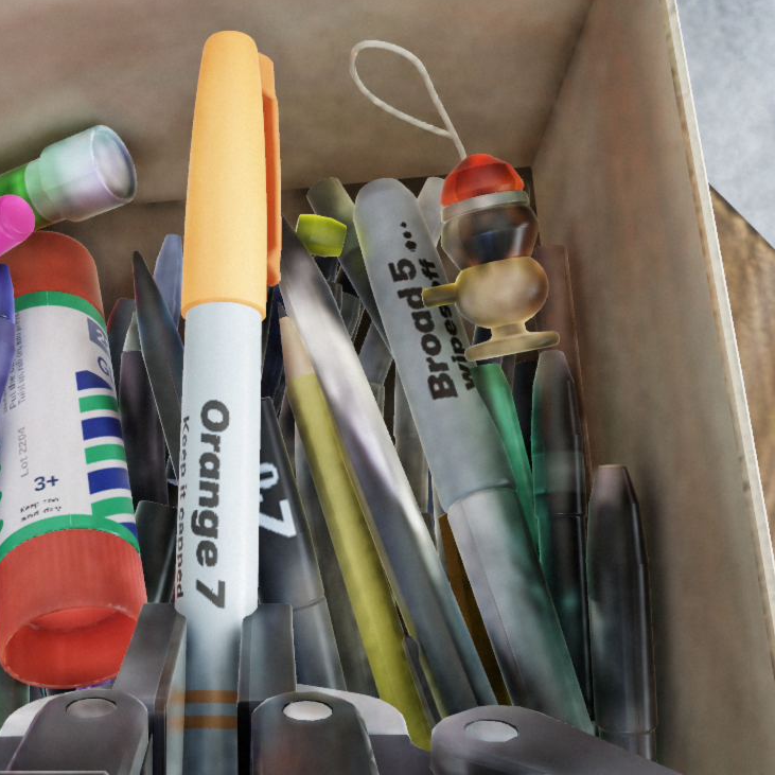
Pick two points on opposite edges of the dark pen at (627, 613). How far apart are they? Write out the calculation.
True size ~ 1.0 cm
Edge pixels: (589, 616), (651, 612)
Size in the image = sqrt((651 - 589)**2 + (616 - 612)**2) = 62 px
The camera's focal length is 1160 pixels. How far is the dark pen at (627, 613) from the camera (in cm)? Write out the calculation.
Depth = focal length * true size / size in the image = 1160 * 1.0 / 62 = 18.7 cm
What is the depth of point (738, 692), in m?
0.162
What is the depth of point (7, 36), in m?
0.209
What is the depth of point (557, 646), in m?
0.190
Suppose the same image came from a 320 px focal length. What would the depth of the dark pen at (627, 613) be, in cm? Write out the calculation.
Depth = focal length * true size / size in the image = 320 * 1.0 / 62 = 5.2 cm
